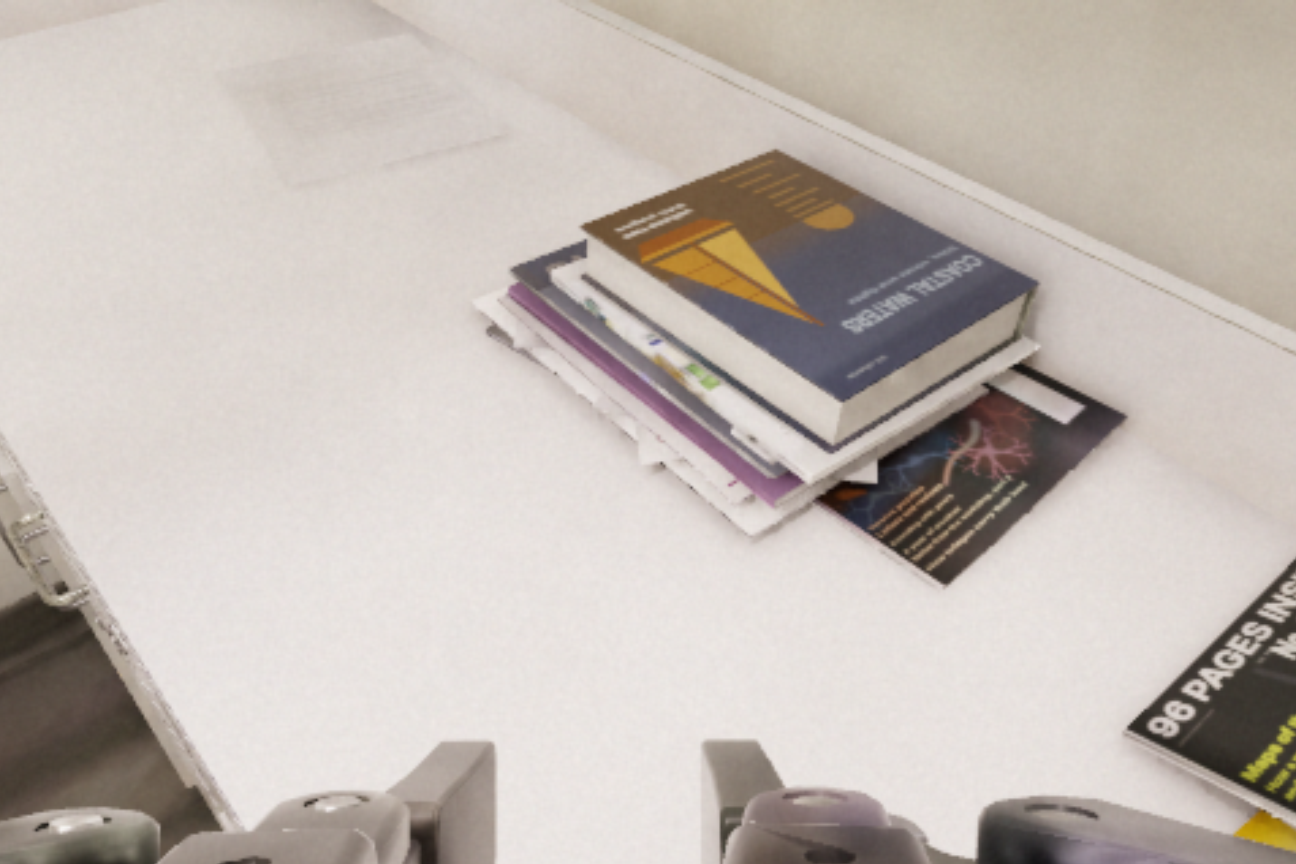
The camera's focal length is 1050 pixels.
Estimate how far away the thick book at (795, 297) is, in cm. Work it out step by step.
Physical span ≈ 25.4 cm
Endpoints: (622, 209), (956, 379)
Span in the image = √((956 - 622)² + (379 - 209)²) = 375 px
Distance = focal length · physical span / span in the image = 1050 · 25.4 / 375 = 71.1 cm
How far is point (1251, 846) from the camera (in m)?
0.07
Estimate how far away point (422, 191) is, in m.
0.92
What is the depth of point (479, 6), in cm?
107.0
